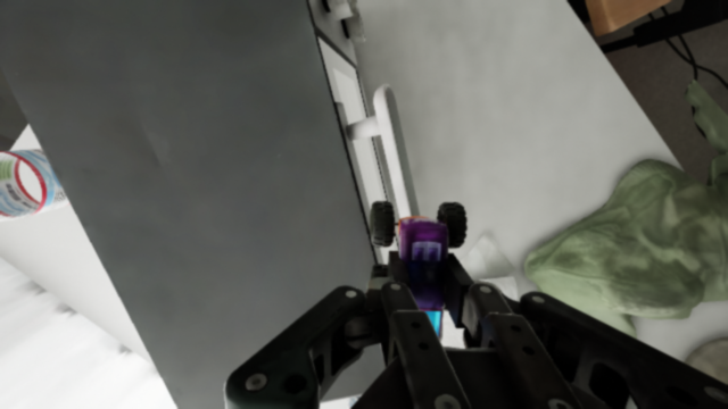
**Can you estimate how far the surface at x=167, y=116 is from the surface at x=587, y=375?**
253 millimeters

**How far away does the surface at x=634, y=249 sit from the point where this was shot?**
409 millimeters

**Not the pixel distance, the real one: how far is the surface at x=394, y=390 from the surface at x=432, y=111?**
369 millimeters

**Is the surface at x=259, y=7 nearer to the camera than the surface at x=394, y=390, or the other way round?**
the surface at x=394, y=390

